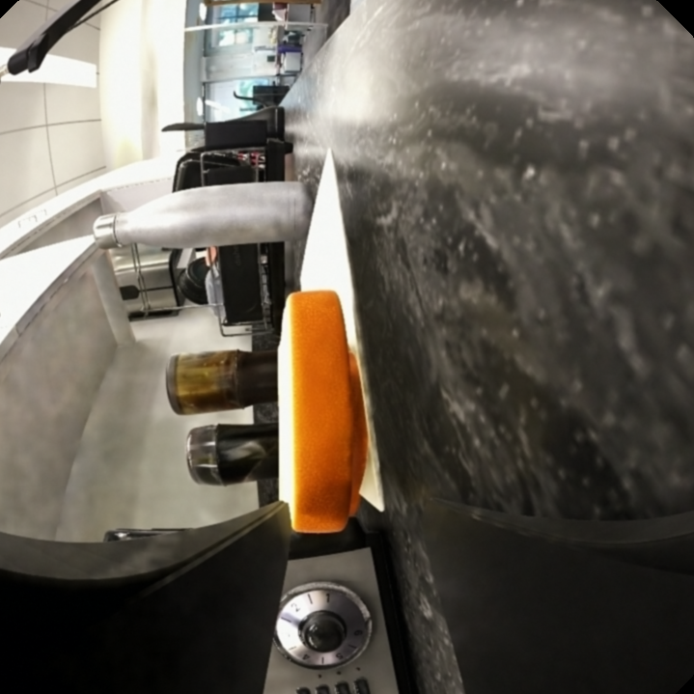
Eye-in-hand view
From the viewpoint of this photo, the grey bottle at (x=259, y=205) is 313 millimetres away.
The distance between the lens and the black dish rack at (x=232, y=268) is 619 millimetres.
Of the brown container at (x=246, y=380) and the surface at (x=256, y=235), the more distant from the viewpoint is the brown container at (x=246, y=380).
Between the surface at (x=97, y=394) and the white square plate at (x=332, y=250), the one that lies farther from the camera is the surface at (x=97, y=394).
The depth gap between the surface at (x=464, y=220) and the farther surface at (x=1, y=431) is 205 millimetres.
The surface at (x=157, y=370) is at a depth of 720 millimetres.
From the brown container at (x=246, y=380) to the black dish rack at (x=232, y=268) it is 296 millimetres.
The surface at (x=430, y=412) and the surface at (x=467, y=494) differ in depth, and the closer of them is the surface at (x=467, y=494).
